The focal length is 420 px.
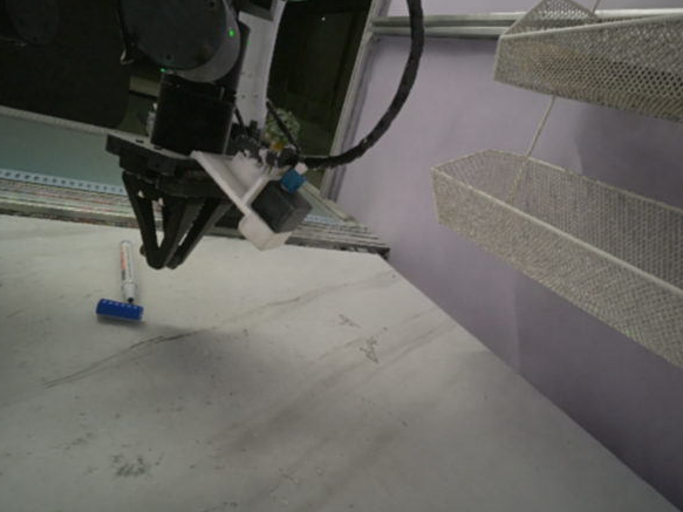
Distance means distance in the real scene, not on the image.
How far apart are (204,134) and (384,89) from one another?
65.8 cm

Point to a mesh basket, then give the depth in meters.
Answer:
[507, 206], 0.378 meters

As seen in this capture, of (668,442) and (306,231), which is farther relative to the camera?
(306,231)

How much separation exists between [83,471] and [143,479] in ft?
0.104

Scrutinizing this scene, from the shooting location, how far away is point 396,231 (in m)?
0.813

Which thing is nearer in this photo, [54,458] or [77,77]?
[54,458]

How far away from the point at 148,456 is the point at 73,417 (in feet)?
0.183

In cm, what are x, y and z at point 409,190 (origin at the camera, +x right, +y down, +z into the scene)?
(12.7, -12.3, 79.0)

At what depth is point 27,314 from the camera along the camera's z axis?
0.339 meters

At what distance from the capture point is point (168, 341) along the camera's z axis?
0.358 meters

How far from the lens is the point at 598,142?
485 mm

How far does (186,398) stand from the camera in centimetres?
30.4

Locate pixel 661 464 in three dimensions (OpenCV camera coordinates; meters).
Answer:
(0.310, 0.202, 0.405)

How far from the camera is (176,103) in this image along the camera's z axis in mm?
311

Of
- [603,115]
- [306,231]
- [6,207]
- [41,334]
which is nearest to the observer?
[41,334]

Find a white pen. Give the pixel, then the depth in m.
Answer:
(128, 272), 0.419 m

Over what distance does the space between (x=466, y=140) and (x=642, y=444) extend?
18.13 inches

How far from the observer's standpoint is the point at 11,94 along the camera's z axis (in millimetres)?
1670

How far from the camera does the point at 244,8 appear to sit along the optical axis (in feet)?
1.078
